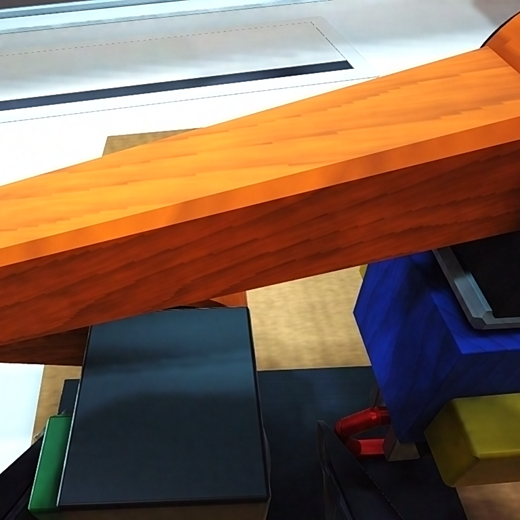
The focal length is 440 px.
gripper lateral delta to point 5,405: left by 2.7 in
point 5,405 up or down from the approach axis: down
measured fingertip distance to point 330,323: 3.1 in
